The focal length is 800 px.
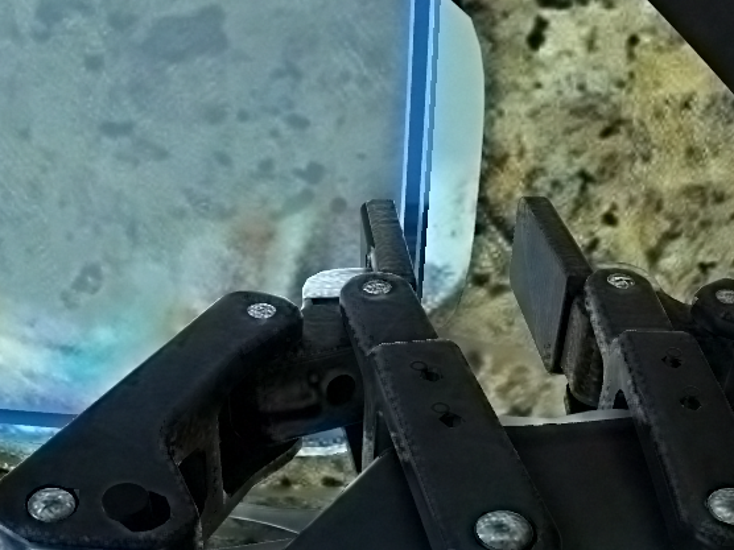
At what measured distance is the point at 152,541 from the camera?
77 mm

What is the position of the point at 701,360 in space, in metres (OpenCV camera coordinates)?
(0.045, 0.012, 0.100)

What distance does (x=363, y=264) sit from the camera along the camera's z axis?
0.531 feet

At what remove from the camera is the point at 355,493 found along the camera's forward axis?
8.9 cm

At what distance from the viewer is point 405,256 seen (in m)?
0.142

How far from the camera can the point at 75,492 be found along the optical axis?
0.082 m

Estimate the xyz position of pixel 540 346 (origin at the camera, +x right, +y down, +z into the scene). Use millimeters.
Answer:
(34, 14, 152)

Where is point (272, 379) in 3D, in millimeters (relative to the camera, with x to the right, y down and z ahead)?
(-14, 16, 118)

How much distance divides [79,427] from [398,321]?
0.047 meters

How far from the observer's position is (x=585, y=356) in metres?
0.132

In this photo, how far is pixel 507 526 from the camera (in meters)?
0.074

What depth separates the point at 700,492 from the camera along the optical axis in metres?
0.078

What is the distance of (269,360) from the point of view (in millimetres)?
114
